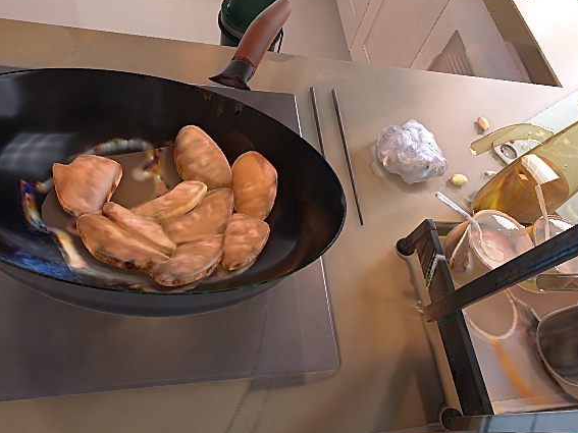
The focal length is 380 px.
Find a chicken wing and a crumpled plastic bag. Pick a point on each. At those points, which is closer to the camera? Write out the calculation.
Chicken wing: at (138, 258), depth ≈ 30.8 cm
Crumpled plastic bag: at (407, 142), depth ≈ 52.6 cm
Compare the depths: 30.8 < 52.6
Answer: chicken wing
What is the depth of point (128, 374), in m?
0.357
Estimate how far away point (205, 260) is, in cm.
32.1
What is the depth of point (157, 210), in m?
0.357
